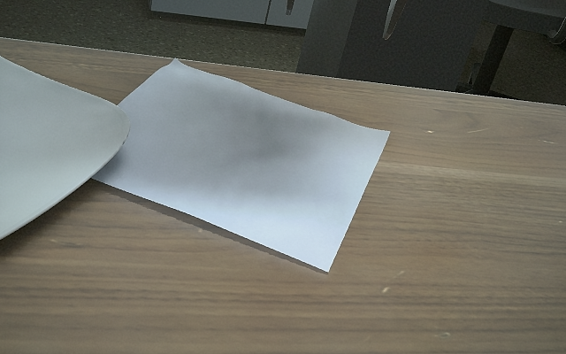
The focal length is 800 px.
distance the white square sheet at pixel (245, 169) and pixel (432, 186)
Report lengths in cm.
11.5
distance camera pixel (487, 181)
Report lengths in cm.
49.4
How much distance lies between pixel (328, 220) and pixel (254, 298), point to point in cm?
7.6
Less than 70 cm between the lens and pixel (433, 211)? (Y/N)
Y
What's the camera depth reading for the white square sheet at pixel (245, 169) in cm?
44.1
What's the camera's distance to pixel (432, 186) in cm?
47.4
